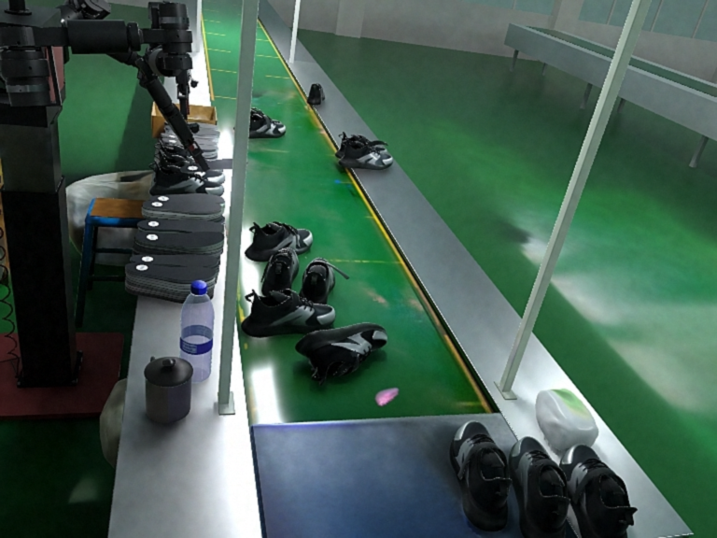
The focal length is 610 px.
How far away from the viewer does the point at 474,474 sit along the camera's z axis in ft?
3.63

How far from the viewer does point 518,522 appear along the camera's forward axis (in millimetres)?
1118

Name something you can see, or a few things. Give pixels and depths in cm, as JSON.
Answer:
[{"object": "clear water bottle", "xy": [200, 330], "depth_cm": 123.0}]

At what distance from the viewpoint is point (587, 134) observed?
1.16m

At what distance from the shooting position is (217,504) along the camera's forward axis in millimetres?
1047

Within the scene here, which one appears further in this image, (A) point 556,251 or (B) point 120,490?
(A) point 556,251

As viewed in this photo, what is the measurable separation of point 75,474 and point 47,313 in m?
0.54

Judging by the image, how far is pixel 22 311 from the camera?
2032 millimetres

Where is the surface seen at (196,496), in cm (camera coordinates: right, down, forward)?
(-27.8, 39.0, 105.4)

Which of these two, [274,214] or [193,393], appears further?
[274,214]

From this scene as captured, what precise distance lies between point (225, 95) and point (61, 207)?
5.501 ft

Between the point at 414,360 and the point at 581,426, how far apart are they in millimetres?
433

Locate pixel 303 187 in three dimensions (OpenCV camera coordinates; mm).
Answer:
(-216, -323, 2431)

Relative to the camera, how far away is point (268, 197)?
2283 millimetres

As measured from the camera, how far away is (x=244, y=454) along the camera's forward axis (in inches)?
45.39

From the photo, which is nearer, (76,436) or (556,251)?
(556,251)

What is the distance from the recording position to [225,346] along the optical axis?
118.4 centimetres

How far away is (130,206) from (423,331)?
4.760 ft
